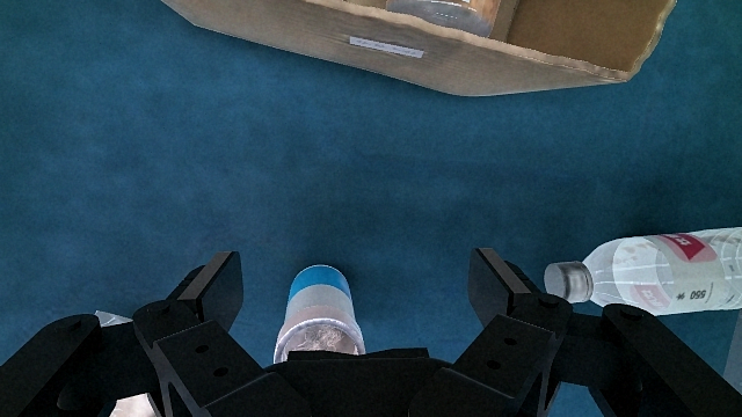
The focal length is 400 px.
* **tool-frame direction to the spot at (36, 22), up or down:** up
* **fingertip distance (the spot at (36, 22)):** 28.2 centimetres
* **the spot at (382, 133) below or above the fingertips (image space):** above
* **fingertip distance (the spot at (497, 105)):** 21.3 centimetres
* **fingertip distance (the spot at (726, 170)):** 37.1 centimetres
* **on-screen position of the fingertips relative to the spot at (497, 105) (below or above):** below
